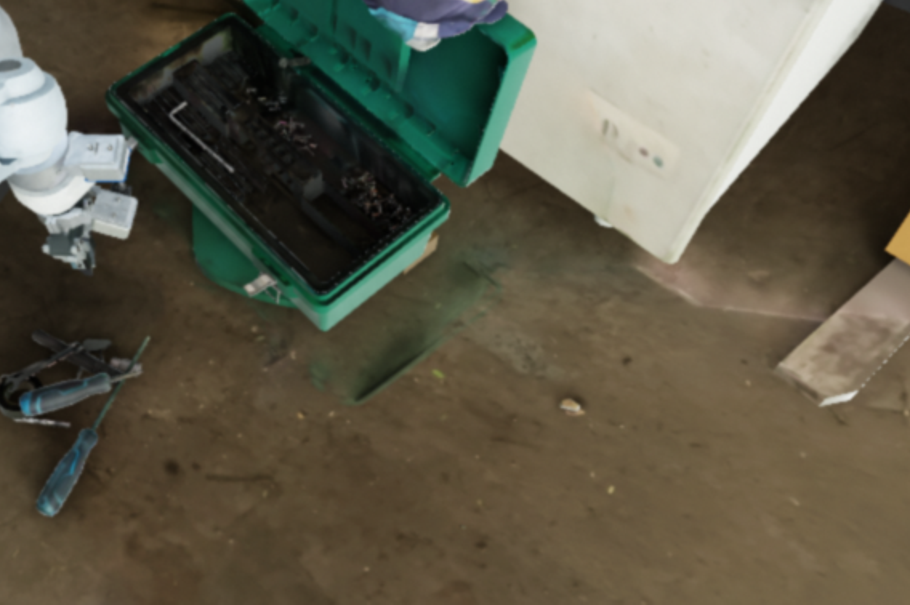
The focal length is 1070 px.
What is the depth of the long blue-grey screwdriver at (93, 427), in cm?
132.2
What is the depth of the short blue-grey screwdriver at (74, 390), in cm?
131.6
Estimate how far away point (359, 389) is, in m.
1.398
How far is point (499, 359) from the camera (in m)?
1.412
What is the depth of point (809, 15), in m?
1.032
